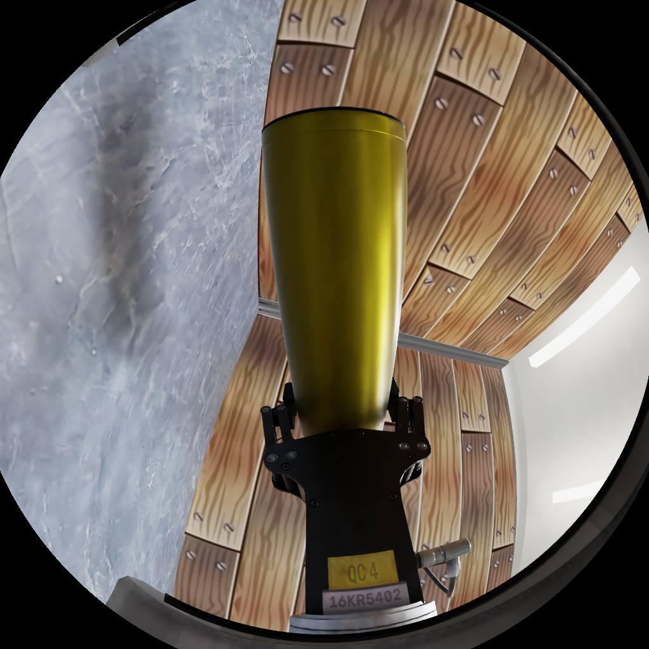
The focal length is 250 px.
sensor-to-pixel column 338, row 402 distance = 125 millimeters
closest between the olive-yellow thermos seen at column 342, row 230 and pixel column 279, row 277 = the olive-yellow thermos seen at column 342, row 230
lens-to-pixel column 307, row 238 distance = 86 millimeters
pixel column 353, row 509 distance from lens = 86 millimeters
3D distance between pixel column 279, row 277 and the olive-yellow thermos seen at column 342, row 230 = 38 millimeters
